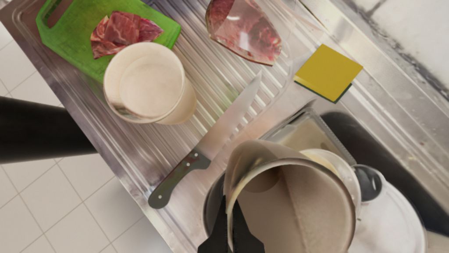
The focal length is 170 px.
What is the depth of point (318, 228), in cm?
11.8
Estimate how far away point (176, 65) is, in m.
0.250
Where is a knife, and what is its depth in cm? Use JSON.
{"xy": [201, 153], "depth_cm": 33.7}
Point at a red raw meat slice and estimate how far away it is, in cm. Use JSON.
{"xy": [99, 44], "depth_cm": 35.5}
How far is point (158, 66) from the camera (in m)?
0.252
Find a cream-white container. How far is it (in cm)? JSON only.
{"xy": [137, 92], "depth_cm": 25.0}
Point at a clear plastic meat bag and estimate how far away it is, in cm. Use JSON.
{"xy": [278, 34], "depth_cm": 31.6}
